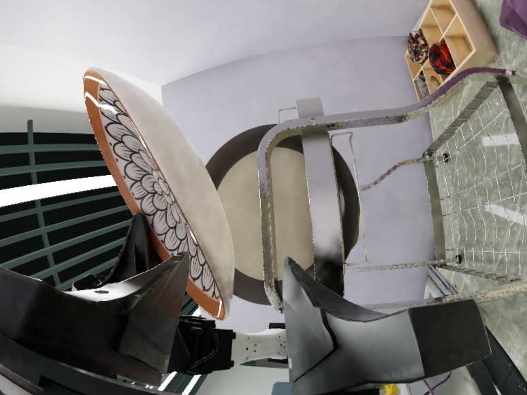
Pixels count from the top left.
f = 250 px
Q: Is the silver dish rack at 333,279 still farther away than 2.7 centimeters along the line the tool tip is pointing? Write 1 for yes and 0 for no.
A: 1
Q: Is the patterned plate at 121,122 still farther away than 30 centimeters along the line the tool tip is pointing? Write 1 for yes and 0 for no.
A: 0
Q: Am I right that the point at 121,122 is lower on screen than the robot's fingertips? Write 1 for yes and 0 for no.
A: 0
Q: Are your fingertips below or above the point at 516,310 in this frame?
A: Above
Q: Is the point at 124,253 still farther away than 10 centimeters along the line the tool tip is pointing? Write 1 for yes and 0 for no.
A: 0
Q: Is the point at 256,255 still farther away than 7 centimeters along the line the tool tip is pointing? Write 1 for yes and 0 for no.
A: 1
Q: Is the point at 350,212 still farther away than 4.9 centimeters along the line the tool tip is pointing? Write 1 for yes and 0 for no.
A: 1
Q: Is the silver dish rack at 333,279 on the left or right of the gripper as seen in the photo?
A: Right
